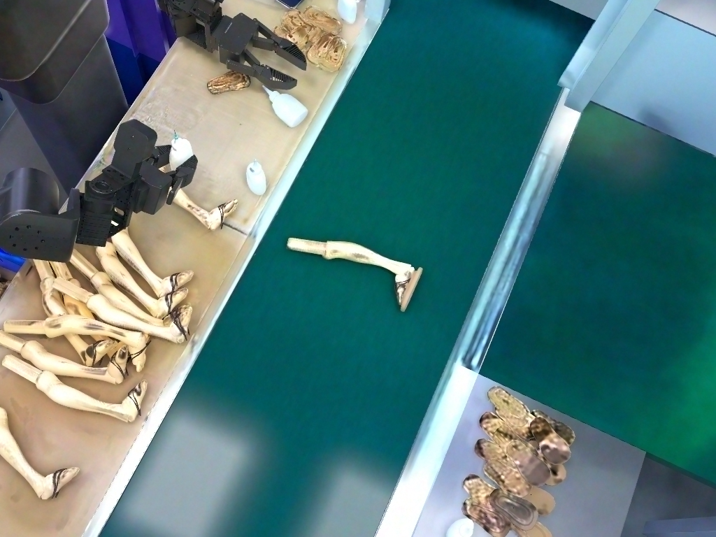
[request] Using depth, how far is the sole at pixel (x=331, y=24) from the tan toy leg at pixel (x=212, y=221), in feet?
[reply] 1.6
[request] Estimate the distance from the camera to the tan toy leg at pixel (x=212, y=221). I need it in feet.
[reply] 4.6
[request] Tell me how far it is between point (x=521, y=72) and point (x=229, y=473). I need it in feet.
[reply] 3.2
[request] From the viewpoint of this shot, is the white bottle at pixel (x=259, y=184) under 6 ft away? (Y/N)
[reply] Y
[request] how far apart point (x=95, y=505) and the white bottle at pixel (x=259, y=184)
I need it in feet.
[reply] 2.0
